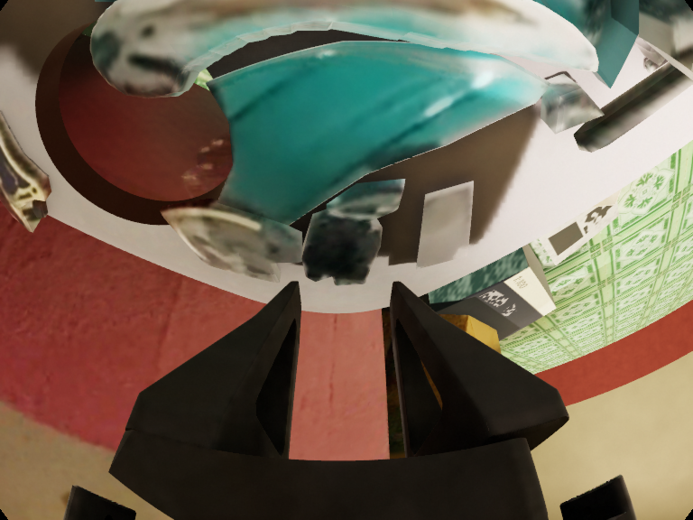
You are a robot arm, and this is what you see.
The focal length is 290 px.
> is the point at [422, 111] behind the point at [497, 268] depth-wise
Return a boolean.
False
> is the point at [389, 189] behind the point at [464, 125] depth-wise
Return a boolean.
True
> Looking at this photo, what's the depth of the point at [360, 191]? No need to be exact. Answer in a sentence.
I'd estimate 0.09 m.
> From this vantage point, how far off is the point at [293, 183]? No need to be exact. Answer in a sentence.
It's roughly 0.09 m from the lens.
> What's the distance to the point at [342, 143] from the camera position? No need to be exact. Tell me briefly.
Close to 0.07 m.
